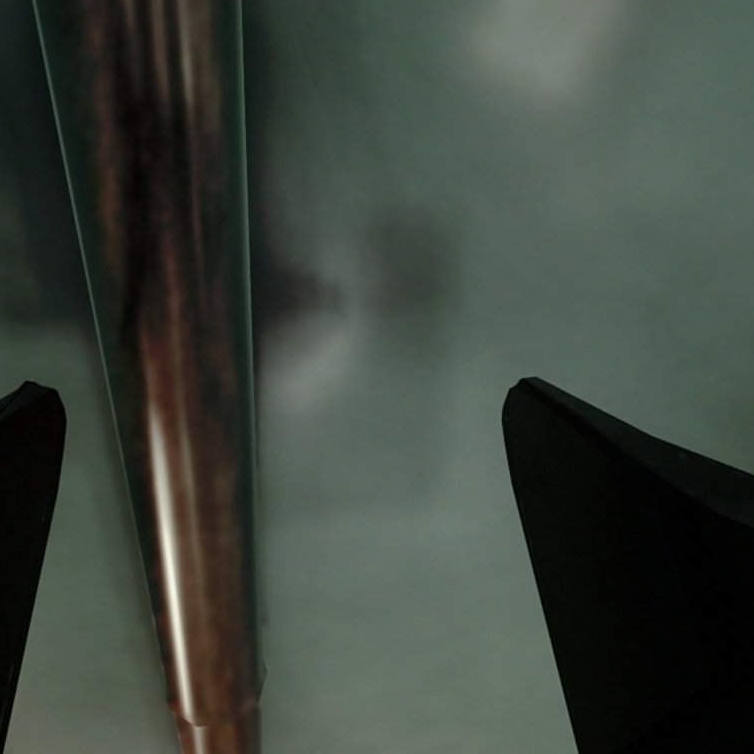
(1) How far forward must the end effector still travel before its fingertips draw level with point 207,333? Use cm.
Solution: 1.1
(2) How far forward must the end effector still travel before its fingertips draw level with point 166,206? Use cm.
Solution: 1.6
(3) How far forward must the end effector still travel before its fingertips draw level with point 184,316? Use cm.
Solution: 1.1
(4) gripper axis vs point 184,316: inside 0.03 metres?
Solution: Yes.
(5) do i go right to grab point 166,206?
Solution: No.
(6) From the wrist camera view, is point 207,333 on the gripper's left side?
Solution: Yes.
